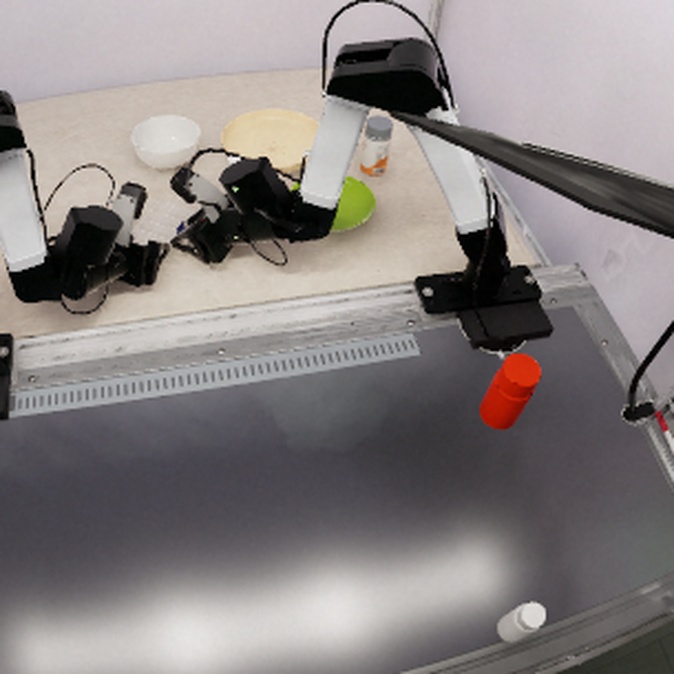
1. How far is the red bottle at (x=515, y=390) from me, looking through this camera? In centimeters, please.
around 73.9 cm
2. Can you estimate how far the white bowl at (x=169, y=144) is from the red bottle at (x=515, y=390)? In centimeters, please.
around 80.0 cm
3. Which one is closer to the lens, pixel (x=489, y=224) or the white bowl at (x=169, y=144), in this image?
pixel (x=489, y=224)
